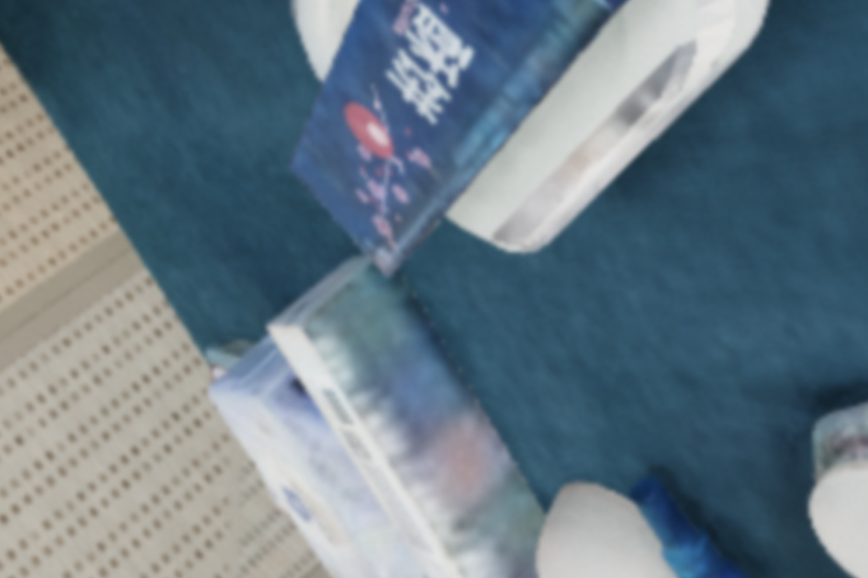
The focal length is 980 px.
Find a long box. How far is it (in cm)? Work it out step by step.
Pixel: (414, 425)
Edge pixels: (378, 504), (492, 430)
Size in pixels = sqrt((492 - 378)^2 + (504 - 430)^2) = 136 px
True size: about 8.5 cm
Depth = focal length * true size / size in pixels = 980 * 8.5 / 136 = 61.2 cm
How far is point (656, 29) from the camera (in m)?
0.245
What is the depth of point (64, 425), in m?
1.197
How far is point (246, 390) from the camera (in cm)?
63.7
